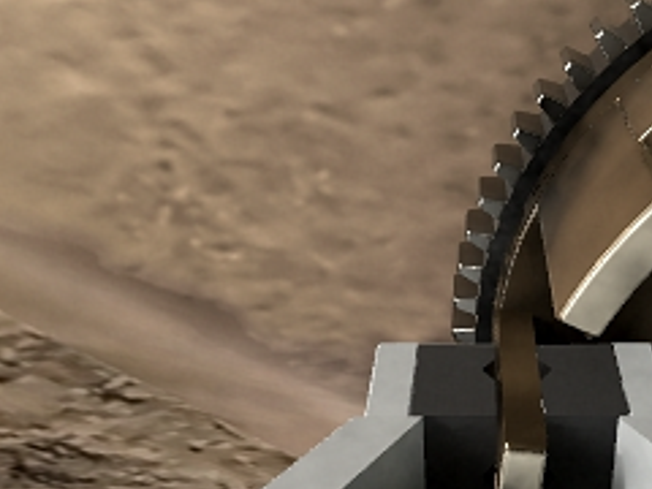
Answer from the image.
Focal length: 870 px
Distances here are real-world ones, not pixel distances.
Question: How far do you reckon the point at x=512, y=251 is from the point at x=457, y=357?
Answer: approximately 1.6 cm

Question: Tell me if the point at x=588, y=403 is nearer to the camera than 5.3 cm.
Answer: nope

Question: What's the spatial distance between the point at x=300, y=468 and the point at x=618, y=96?
Answer: approximately 5.5 cm

Question: Estimate how far the point at x=588, y=403 lies from the point at x=626, y=69 in the physical scene.
Answer: approximately 4.0 cm

Question: What's the range from the camera to the point at x=457, y=357?
Answer: approximately 10.3 cm

Question: Is the point at x=300, y=468 nearer to the camera than the point at x=512, y=251, or the other way round?
Answer: the point at x=300, y=468

Question: What is the distance between the camera and the point at x=430, y=471?
Answer: approximately 9.7 cm

